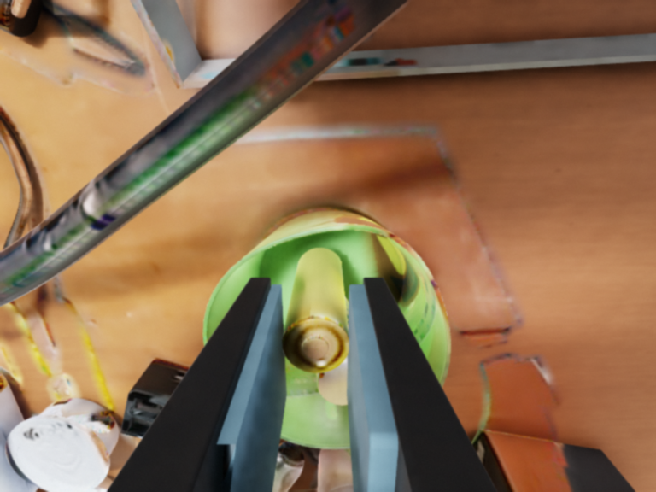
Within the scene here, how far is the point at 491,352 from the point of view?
0.474 feet

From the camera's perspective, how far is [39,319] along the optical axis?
0.460ft

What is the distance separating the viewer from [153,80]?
11.2 cm

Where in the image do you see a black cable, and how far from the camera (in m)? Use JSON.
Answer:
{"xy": [24, 171], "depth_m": 0.117}

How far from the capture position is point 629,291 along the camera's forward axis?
0.444ft

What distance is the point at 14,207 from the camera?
0.411ft

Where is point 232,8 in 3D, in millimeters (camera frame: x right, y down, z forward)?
(-28, -71, 105)

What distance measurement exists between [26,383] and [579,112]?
0.236m

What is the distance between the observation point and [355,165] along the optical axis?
0.120 metres

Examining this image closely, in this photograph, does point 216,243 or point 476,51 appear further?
point 216,243

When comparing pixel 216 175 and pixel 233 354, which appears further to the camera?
pixel 216 175

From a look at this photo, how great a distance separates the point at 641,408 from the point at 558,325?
61 millimetres

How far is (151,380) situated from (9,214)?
0.078 metres

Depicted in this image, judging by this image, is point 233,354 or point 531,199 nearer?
point 233,354

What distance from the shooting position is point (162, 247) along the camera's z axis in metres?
0.130

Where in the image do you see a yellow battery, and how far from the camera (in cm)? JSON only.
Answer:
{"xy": [321, 330], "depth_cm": 7.2}

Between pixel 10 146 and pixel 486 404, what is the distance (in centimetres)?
20.2

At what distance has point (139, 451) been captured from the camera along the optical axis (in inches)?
1.35

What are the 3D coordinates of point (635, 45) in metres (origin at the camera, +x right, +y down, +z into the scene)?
(0.086, -0.056, 0.099)
